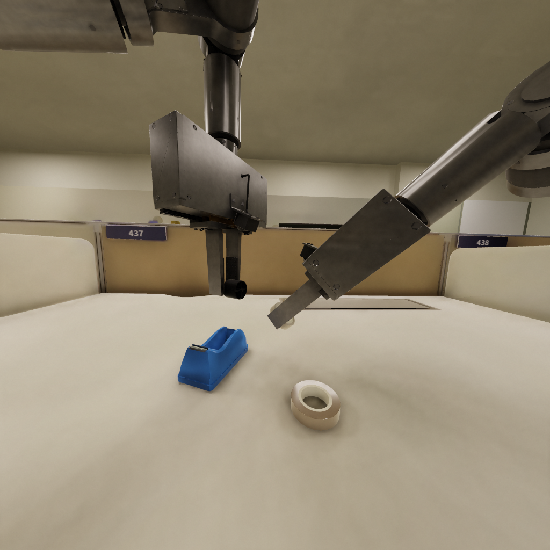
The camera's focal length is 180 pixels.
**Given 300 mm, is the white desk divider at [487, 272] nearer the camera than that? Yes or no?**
No

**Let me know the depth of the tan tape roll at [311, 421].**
About 168 mm.

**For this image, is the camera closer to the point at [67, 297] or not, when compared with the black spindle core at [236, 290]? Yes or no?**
No

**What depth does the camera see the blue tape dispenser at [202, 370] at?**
Close to 216 mm.

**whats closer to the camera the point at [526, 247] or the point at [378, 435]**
The point at [378, 435] is the nearer one.

